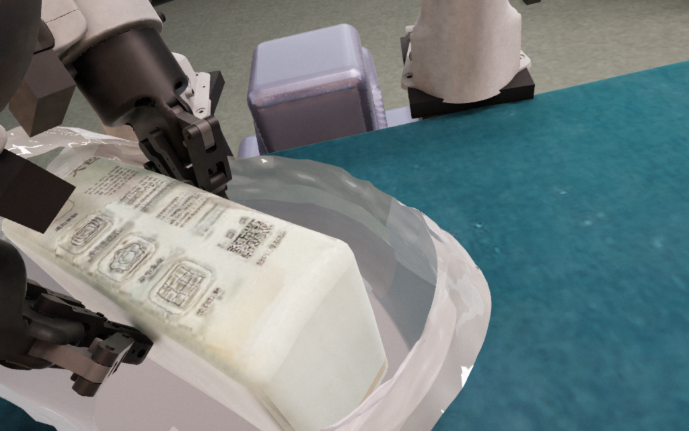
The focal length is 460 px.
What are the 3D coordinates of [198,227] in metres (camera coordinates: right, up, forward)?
(-0.099, -0.008, 0.312)

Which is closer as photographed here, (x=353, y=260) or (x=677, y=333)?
(x=353, y=260)

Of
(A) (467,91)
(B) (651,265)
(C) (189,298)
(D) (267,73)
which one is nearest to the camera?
(C) (189,298)

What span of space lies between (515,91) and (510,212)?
21.3 centimetres

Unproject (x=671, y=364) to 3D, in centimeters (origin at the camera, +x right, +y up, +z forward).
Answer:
(26.8, -12.2, 37.8)

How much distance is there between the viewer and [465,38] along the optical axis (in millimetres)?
587

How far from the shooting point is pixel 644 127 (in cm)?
56.7

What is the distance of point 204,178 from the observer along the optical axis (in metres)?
0.349

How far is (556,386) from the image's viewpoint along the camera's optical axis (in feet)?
1.260

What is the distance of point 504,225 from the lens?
0.508 m

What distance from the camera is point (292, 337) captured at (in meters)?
0.252

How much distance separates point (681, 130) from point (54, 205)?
0.642 meters

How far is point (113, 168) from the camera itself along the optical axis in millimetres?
381

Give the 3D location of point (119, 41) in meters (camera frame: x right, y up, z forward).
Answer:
(-0.160, 0.124, 0.328)

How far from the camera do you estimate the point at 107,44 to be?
32.5 cm

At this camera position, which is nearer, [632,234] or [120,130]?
[632,234]

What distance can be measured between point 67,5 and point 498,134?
494 millimetres

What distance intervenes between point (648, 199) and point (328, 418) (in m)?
0.412

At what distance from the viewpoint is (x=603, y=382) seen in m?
0.379

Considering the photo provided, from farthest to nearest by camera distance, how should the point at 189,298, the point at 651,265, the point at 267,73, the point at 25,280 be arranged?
the point at 267,73 > the point at 651,265 > the point at 189,298 > the point at 25,280

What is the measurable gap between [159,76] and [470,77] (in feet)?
1.384

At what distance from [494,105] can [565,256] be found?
0.894ft

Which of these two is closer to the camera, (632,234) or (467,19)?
(632,234)
